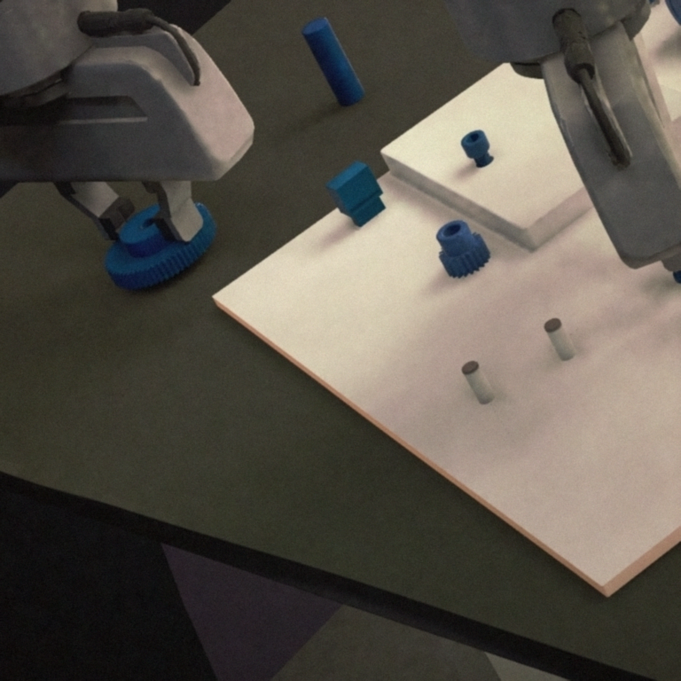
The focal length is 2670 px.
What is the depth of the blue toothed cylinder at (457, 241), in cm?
126.2
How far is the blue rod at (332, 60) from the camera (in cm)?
144.9
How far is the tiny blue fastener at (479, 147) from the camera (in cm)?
123.2
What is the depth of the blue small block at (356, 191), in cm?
133.5
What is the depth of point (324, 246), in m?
1.33
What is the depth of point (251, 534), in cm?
116.1
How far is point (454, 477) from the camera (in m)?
1.11
